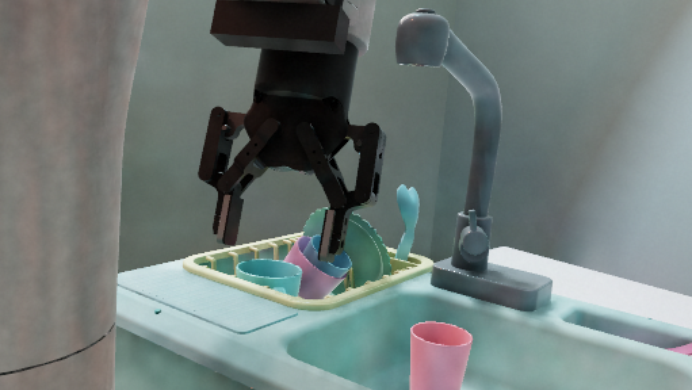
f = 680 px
the camera and the yellow dish rack seen at (401, 267) less than 1 foot apart?
Answer:
nope
distance camera the teal spoon seen at (411, 209)
Answer:
That's 1.9 feet.
Compute the depth of the spot at (341, 160) in camera coordinates.
Answer:
Close to 5.3 feet.
Which is the closer of the two, the spot at (459, 197) or the spot at (626, 256)?
Answer:
The spot at (626, 256), by the look of it.
